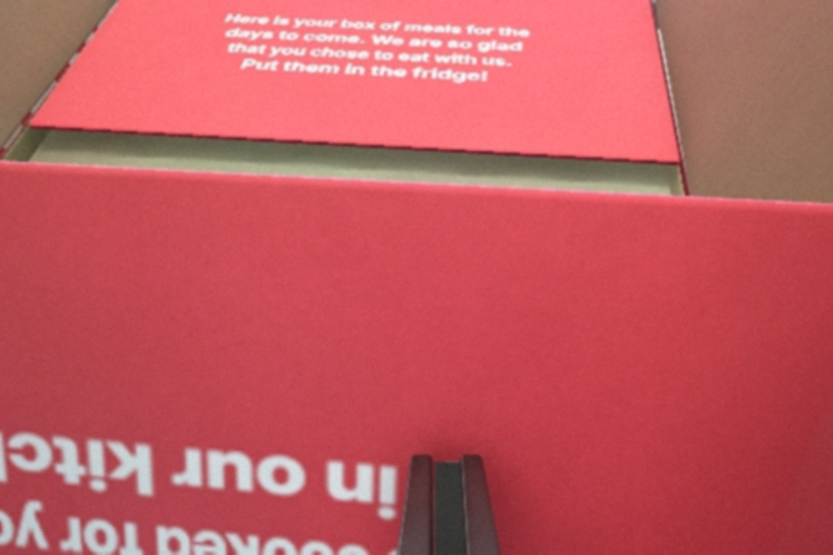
### What forward distance along the tool axis separates the fingertips from the spot at [111, 53]? Tell me briefly.
27.9 centimeters or so.

### How far is the spot at [775, 108] displaced vertically from the end effector's aim, in the end effector frame? Tell me briefly.
Estimate: 6.1 centimeters up.

### how should the end effector move to reach the spot at [318, 470], relative to itself
Tell me briefly.
Estimate: 2.5 centimeters left, 0.8 centimeters up and 0.5 centimeters forward.

### Left or right: which way must the jaws travel to line up with the spot at [775, 108]? Tell me briefly.
Should be right.

### Determine the lateral and vertical displacement of the end effector required to align it with the spot at [111, 53] in the gripper's own frame. Tell me briefly.
I'd say 17.1 centimeters left and 7.5 centimeters up.

